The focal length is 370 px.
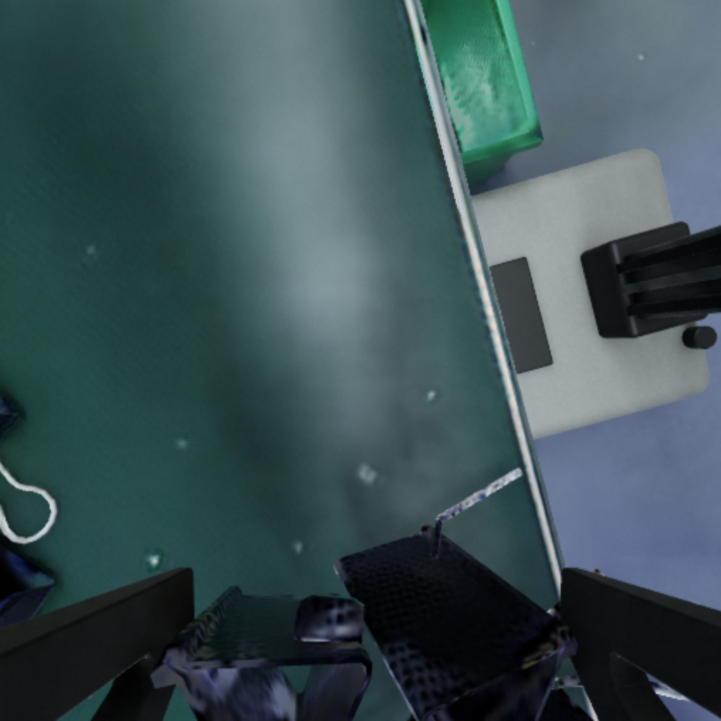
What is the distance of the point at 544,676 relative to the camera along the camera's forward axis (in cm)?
6.7

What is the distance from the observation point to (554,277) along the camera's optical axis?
668 mm

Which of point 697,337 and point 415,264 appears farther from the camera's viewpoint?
point 697,337

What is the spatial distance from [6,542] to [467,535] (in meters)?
0.165

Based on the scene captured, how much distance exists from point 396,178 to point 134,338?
0.106 metres

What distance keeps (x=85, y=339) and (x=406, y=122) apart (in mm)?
132

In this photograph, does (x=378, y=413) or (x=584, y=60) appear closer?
(x=378, y=413)

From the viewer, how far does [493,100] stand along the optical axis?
2.094 feet

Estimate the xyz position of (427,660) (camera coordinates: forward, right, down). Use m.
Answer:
(0.068, 0.012, 0.054)

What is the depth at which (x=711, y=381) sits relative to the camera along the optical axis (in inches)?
34.05

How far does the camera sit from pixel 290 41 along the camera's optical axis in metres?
0.123

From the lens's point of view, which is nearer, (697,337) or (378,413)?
(378,413)

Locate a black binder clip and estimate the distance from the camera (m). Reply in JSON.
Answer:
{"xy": [47, 527], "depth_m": 0.131}

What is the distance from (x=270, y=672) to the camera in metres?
0.088

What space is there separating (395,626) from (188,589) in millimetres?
42

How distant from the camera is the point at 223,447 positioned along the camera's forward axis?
0.431ft

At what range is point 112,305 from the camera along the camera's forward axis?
0.129 metres

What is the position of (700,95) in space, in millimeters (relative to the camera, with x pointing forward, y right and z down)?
(829, 753, -587)
